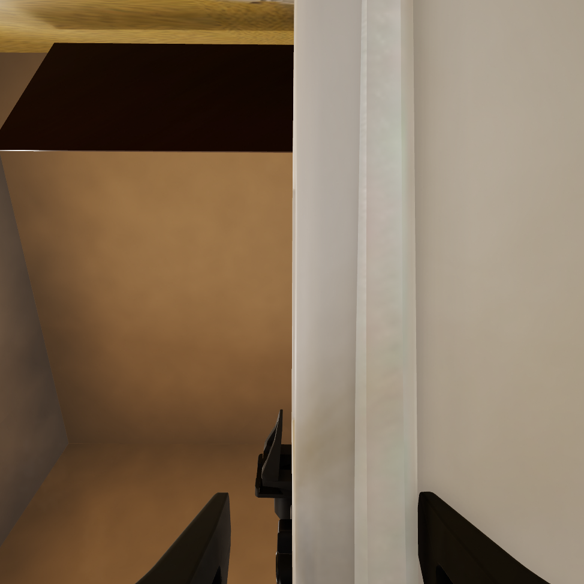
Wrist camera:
> How much larger is the depth of the dark brown panel at (202, 105) than that of the surface at (469, 94) (inches)? Roughly is fine.
65 inches
> Could you estimate how far the surface at (301, 89) is from the camera (inches)? Roughly is fine.
4 inches
> From the camera's point of view, is the surface at (170, 576) or the lidded container at (321, 358) farther away?
the lidded container at (321, 358)
> Distance, the lidded container at (321, 358) to the dark brown panel at (202, 105) (inches)? Roughly is fine.
73 inches
> Can you tell how far the surface at (473, 423) is from the camera (inches)? Roughly is fine.
4 inches
